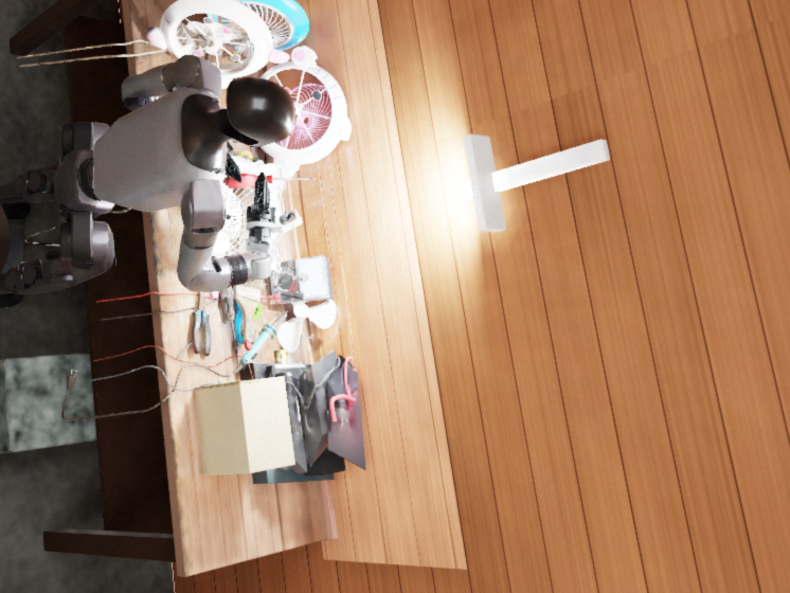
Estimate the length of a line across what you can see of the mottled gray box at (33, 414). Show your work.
Physical span ≈ 22.8 cm
Endpoints: (29, 356), (36, 448)
Span in pixels = √((36 - 29)² + (448 - 356)²) = 92 px
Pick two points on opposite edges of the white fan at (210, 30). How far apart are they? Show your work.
Physical span ≈ 26.6 cm
Endpoints: (170, 5), (263, 65)
Span in pixels = √((263 - 170)² + (65 - 5)²) = 111 px
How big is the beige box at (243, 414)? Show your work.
Physical span ≈ 18.9 cm
Endpoints: (240, 381), (249, 473)
Span in pixels = √((249 - 240)² + (473 - 381)²) = 92 px
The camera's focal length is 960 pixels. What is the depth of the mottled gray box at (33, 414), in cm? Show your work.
Distance = focal length × physical span / span in pixels = 960 × 22.8 / 92 = 237.9 cm
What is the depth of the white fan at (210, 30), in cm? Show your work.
Distance = focal length × physical span / span in pixels = 960 × 26.6 / 111 = 230.1 cm
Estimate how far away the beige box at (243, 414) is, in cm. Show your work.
Distance = focal length × physical span / span in pixels = 960 × 18.9 / 92 = 197.2 cm
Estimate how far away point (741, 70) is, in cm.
162.4
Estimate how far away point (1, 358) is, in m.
2.63
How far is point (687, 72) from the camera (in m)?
1.70
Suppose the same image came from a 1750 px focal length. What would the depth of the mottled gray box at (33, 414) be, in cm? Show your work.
Distance = focal length × physical span / span in pixels = 1750 × 22.8 / 92 = 433.7 cm
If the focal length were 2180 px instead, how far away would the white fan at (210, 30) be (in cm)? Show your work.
Distance = focal length × physical span / span in pixels = 2180 × 26.6 / 111 = 522.4 cm
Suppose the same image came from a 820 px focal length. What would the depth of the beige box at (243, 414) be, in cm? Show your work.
Distance = focal length × physical span / span in pixels = 820 × 18.9 / 92 = 168.5 cm
